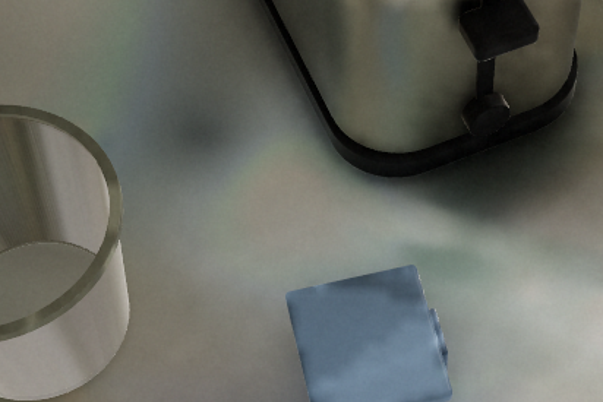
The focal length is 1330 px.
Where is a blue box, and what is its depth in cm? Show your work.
Pixel: (344, 325)
Edges: (303, 375), (444, 342)
Span in pixels = sqrt((444 - 303)^2 + (375 - 342)^2) = 145 px
True span: about 7.4 cm
Depth = focal length * true span / span in pixels = 1330 * 7.4 / 145 = 67.9 cm
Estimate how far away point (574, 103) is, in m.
0.81
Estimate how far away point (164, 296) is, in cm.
74.2
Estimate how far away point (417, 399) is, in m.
0.66
